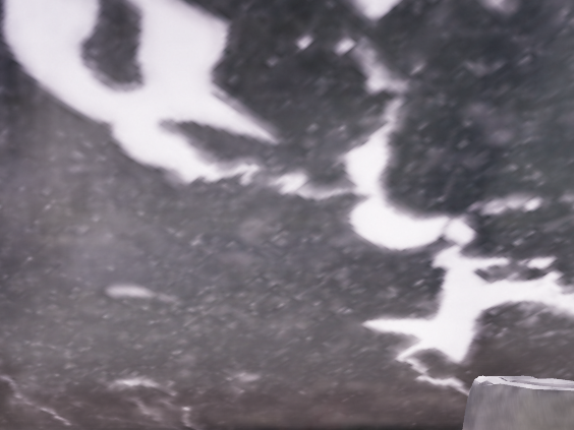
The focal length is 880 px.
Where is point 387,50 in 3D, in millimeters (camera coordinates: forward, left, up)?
(78, -9, 15)

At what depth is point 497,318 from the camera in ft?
0.35

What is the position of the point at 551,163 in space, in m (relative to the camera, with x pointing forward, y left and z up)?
(0.088, -0.026, 0.005)

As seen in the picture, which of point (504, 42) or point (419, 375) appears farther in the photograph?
point (419, 375)

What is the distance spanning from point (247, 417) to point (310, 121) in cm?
5.5

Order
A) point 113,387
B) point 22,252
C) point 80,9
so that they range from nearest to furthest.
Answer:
point 80,9 < point 22,252 < point 113,387

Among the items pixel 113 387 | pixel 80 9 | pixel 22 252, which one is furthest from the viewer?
pixel 113 387

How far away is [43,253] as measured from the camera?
0.10m

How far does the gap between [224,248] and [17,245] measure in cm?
2.2

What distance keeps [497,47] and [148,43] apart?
31 mm

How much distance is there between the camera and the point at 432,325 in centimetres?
10.8

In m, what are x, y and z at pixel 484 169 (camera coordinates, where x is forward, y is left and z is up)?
(0.089, -0.020, 0.005)

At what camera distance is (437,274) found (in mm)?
101

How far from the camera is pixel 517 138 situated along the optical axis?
86 mm

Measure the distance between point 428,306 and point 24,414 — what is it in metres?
0.06

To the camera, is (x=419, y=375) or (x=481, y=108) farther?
(x=419, y=375)

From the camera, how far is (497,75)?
0.262 ft

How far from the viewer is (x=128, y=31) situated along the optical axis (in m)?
0.07

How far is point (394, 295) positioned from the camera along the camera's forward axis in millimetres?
103

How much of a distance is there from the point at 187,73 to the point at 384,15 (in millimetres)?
18

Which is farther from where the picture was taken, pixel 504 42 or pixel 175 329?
pixel 175 329

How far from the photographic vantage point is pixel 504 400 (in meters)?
0.09
